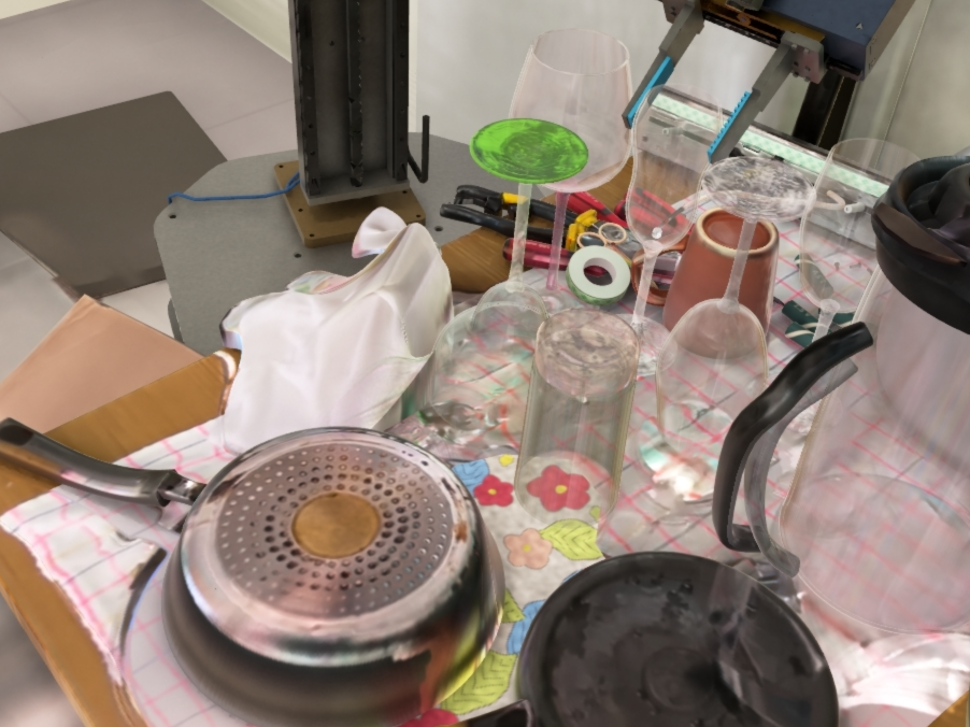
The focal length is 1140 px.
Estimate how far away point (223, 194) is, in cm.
158.3
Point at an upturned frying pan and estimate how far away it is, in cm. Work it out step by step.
Position in the image: (388, 571)
Endpoints: (237, 718), (244, 451)
Apparent size = √((244 - 237)² + (718 - 451)²) = 267 px
Actual size ≈ 15.7 cm
Distance from the camera = focal length · actual size / apparent size = 1140 · 15.7 / 267 = 67.0 cm
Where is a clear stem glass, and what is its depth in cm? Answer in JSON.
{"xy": [668, 200], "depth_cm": 73.1}
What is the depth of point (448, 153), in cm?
168.7
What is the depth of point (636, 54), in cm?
166.3
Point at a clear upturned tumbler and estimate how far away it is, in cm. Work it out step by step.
Position in the image: (555, 435)
Endpoints: (560, 528), (593, 308)
Apparent size = √((593 - 560)² + (528 - 308)²) = 222 px
Actual size ≈ 14.6 cm
Distance from the camera = focal length · actual size / apparent size = 1140 · 14.6 / 222 = 75.0 cm
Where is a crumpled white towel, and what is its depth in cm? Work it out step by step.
Position in the image: (300, 329)
Endpoints: (223, 427), (449, 274)
Apparent size = √((449 - 223)² + (427 - 274)²) = 273 px
Actual size ≈ 19.3 cm
Distance from the camera = focal length · actual size / apparent size = 1140 · 19.3 / 273 = 80.6 cm
